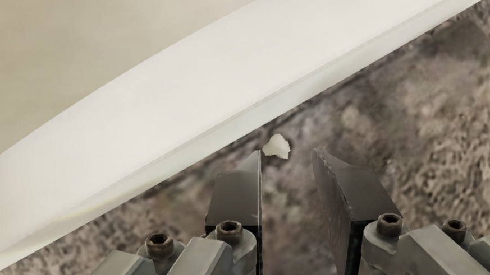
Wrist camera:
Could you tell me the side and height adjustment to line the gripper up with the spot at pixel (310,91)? Right: 0.011 m / up: 0.020 m
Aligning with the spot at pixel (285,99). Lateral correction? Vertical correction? Left: 0.000 m / up: 0.019 m
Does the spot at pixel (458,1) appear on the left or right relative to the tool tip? Right
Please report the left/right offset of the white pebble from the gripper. Left: 0.003 m
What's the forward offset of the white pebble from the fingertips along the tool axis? 0.019 m
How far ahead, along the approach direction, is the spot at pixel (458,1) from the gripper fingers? 0.026 m
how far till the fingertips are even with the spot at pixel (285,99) 0.009 m
